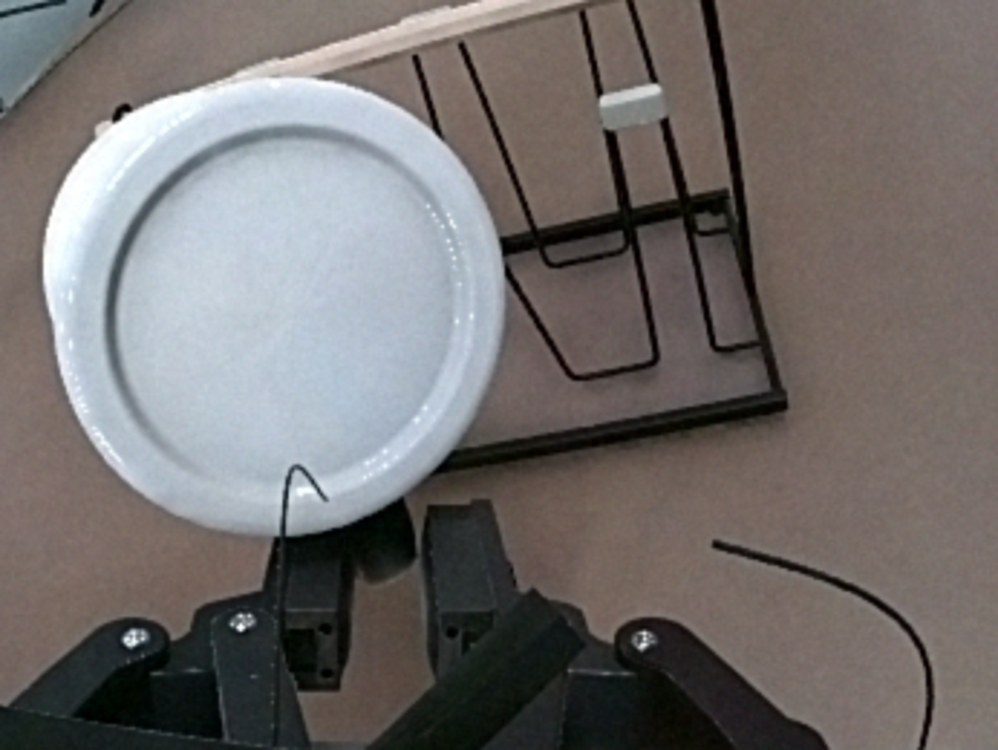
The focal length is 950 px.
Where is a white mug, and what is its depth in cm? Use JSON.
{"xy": [188, 217], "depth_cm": 16.3}
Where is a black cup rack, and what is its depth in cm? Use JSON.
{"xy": [690, 344], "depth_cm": 41.0}
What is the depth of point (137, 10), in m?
0.919
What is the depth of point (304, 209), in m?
0.170
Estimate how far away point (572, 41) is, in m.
0.598
